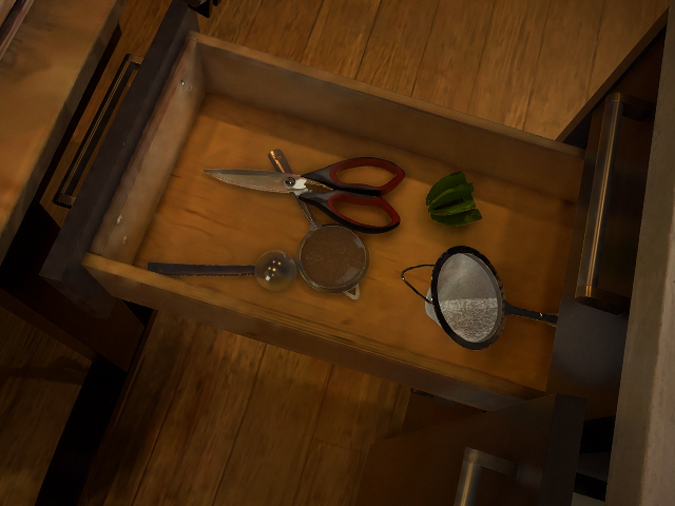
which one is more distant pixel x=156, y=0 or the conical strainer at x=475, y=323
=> pixel x=156, y=0
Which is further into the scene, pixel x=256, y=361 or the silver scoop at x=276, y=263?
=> pixel x=256, y=361
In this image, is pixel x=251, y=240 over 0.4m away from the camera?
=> yes
